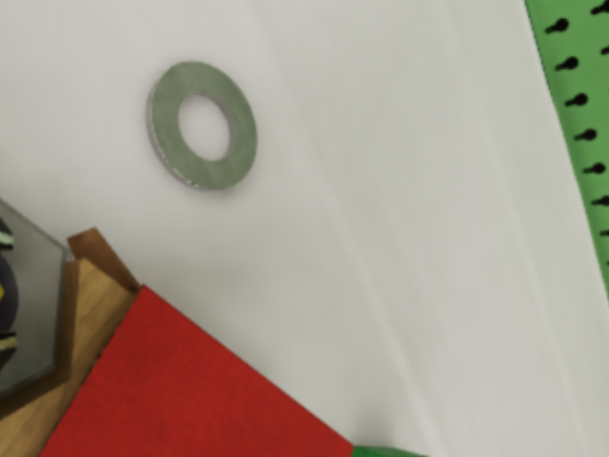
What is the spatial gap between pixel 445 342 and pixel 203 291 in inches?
11.22

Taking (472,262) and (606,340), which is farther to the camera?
(606,340)

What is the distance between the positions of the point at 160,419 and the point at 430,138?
406 mm

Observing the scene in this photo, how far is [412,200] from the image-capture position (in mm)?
478

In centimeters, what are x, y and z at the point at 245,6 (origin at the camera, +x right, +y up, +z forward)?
(-4.4, 15.6, 35.6)

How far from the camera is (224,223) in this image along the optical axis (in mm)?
315

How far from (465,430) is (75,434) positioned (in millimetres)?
430

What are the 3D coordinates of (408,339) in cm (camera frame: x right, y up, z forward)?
(9.0, -10.1, 44.7)

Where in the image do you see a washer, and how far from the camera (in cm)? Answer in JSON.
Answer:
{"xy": [165, 150], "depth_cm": 28.2}

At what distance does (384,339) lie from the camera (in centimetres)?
42.2

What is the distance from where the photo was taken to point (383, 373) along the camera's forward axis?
0.41 metres

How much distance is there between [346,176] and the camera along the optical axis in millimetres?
413

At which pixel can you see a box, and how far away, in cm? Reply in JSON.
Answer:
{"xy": [202, 432], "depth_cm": 20.5}

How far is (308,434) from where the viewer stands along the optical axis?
251 mm

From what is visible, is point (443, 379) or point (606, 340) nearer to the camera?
point (443, 379)

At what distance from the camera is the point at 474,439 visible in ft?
1.66

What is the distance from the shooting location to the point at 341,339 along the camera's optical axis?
0.38m

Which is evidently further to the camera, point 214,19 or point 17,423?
point 214,19

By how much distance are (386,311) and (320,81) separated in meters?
0.20
